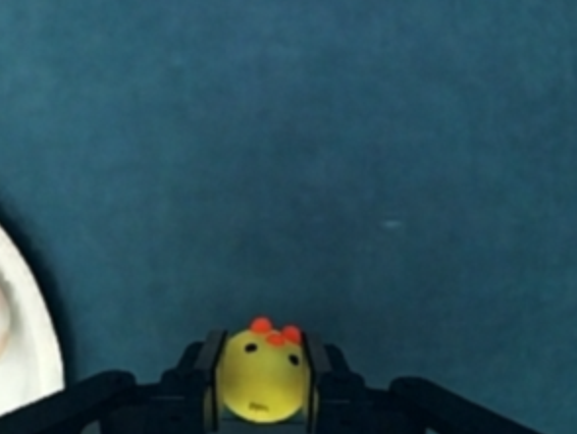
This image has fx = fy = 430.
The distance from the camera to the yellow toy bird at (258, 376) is 12.7 cm.
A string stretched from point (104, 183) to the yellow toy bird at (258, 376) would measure 13.5 cm.
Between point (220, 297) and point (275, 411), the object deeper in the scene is point (220, 297).
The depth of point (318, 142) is 20.9 cm.
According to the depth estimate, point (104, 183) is 20.8 cm from the camera.
